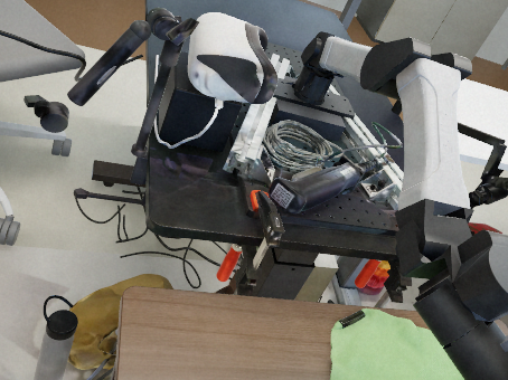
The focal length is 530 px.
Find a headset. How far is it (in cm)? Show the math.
Position in the image: (217, 60)
Endpoints: (188, 60), (270, 60)
Span in pixels = 270 − 188 = 82 px
True span ≈ 11.6 cm
Distance = focal length × true span / span in pixels = 530 × 11.6 / 82 = 75.0 cm
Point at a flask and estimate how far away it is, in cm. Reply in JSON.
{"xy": [48, 361], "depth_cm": 108.9}
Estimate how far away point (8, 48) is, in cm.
127.9
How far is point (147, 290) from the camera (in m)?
0.657
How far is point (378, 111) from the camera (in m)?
1.257
